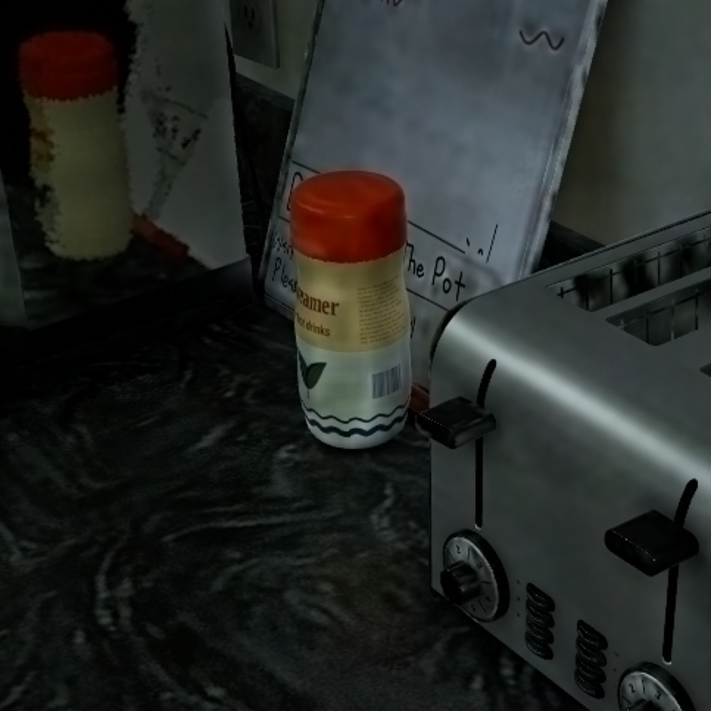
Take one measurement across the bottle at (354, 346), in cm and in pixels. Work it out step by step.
Real size ≈ 7.2 cm
Edges: (297, 349), (409, 344)
Size in the image = √((409 − 297)² + (349 − 344)²) = 112 px
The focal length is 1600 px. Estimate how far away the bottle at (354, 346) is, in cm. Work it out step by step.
Distance = focal length × real size ÷ size in the image = 1600 × 7.2 ÷ 112 = 102.9 cm
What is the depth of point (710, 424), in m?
0.73
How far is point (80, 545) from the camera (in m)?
0.96
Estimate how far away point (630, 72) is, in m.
1.03
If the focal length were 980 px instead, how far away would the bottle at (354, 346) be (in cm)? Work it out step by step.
Distance = focal length × real size ÷ size in the image = 980 × 7.2 ÷ 112 = 63.0 cm
